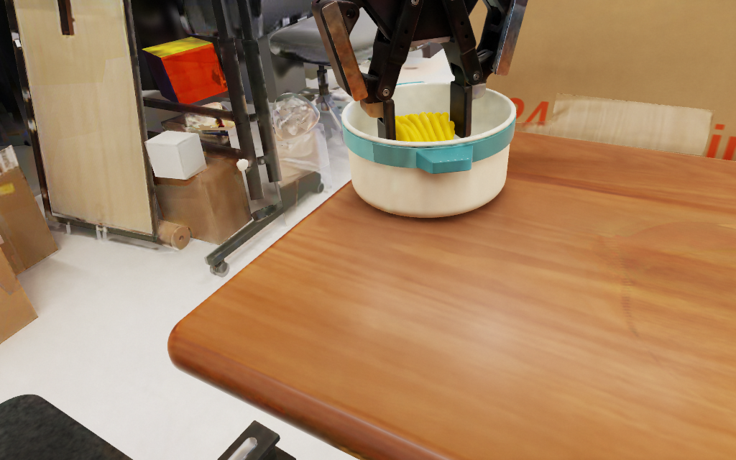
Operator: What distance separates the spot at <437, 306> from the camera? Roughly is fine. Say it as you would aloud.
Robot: eleven inches
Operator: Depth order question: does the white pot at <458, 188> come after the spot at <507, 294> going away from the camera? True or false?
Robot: true
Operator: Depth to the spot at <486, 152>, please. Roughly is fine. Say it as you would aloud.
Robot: thirteen inches
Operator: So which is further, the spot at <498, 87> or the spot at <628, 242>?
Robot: the spot at <498, 87>
